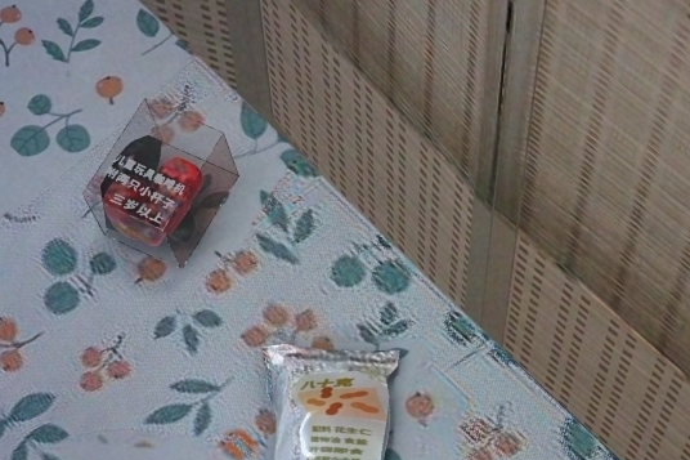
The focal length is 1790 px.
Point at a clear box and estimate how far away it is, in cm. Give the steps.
Pixel: (137, 178)
Opposite edges: (124, 244), (199, 121)
Apparent size = √((199 - 124)² + (244 - 121)²) = 144 px
True size ≈ 13.3 cm
Distance from the camera = focal length × true size / apparent size = 1790 × 13.3 / 144 = 165.3 cm
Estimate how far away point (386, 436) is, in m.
1.545
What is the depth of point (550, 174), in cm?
178.8
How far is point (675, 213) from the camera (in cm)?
167.0
